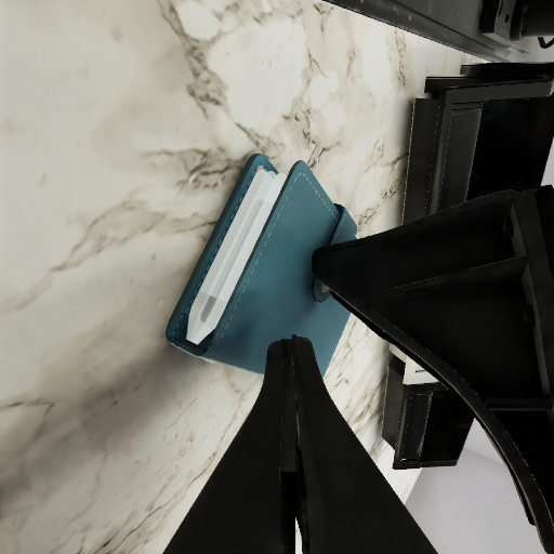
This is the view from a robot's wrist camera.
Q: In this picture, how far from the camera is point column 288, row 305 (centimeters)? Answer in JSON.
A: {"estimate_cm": 17.5}
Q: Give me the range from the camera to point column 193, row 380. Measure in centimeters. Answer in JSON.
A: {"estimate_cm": 17.4}
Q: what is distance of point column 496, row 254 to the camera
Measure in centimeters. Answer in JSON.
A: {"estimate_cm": 14.2}
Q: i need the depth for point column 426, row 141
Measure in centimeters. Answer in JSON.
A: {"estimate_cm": 29.2}
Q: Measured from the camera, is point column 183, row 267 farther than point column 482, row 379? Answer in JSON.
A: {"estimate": true}
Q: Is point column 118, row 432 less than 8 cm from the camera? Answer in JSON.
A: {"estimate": false}
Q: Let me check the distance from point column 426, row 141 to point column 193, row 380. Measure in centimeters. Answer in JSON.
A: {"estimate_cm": 22.5}
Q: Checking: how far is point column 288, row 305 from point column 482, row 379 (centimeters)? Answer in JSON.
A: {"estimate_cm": 7.6}
